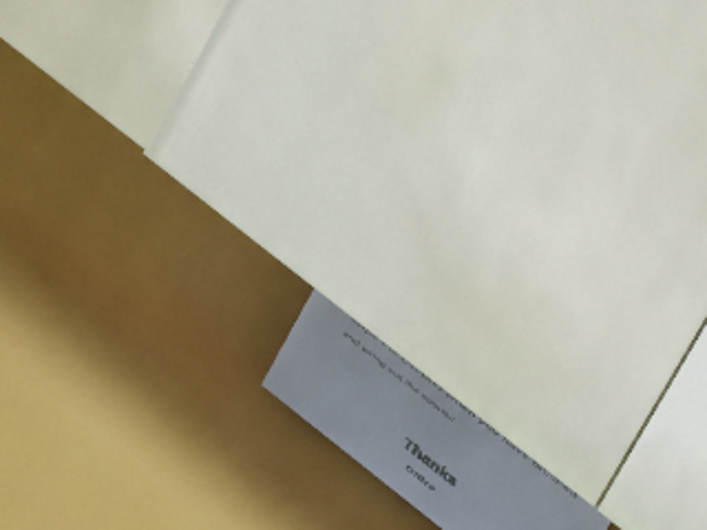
What distance separates the cabinet door at (473, 102) from the camera? The range from the camera to the cabinet door at (473, 102) is 9.4 feet.
Guess how far the point at (115, 330) is from the lens. The point at (115, 330) appears at a camera distance of 11.2 feet.
Which sits further from the lens, the point at (65, 489) or the point at (553, 400)? Of the point at (553, 400) and the point at (65, 489), the one farther from the camera is the point at (65, 489).
How far is the point at (613, 27) to the cabinet door at (473, 102)? The 3D distance between the point at (613, 27) and the cabinet door at (473, 102) comes to 0.4 feet.
